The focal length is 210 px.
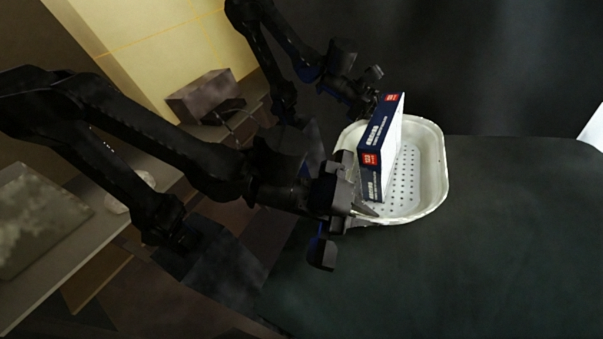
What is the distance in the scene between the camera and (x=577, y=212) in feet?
1.06

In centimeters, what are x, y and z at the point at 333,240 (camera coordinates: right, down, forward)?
(6.1, 13.8, 40.1)

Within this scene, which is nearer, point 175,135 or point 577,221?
point 175,135

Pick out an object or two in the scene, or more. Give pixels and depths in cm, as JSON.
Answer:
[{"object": "printed box", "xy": [371, 146], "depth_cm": 31.9}, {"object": "brown box", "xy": [189, 105], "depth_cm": 107.6}]

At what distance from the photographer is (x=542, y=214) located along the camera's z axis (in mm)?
335

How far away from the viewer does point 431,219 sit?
0.38 meters

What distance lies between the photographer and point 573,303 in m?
0.26

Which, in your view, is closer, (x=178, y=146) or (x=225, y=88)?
(x=178, y=146)

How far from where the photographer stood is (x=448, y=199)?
15.56 inches

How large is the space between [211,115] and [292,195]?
38.77 inches

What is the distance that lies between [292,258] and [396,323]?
0.622 ft

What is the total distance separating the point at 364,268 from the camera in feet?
1.15

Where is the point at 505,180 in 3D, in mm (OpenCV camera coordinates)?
(387, 22, 391)

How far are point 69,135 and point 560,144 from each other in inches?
33.03

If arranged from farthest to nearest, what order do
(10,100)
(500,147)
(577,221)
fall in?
1. (500,147)
2. (577,221)
3. (10,100)

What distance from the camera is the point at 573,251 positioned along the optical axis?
0.29 m

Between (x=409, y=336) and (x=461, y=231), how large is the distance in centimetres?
18.9

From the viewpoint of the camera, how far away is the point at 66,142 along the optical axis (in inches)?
10.67
